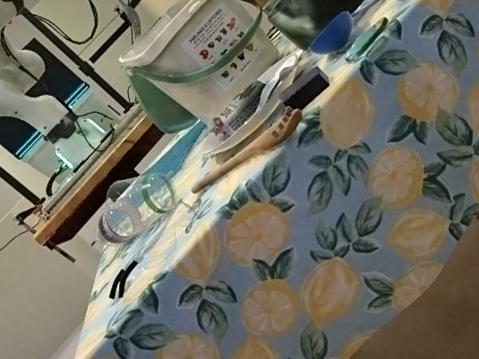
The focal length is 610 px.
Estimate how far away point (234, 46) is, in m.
1.16
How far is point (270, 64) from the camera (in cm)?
125.1
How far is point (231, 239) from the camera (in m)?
0.75
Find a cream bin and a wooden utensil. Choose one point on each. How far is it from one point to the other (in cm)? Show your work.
Cream bin: pixel (175, 68), depth ~ 114.8 cm
Wooden utensil: pixel (284, 126), depth ~ 75.7 cm
Difference across the image ~ 22.0 cm
Depth difference = 114.8 - 75.7 = 39.1 cm
Distance = sqrt(difference across the image**2 + depth difference**2) = sqrt(22.0**2 + 39.1**2) = 44.9 cm
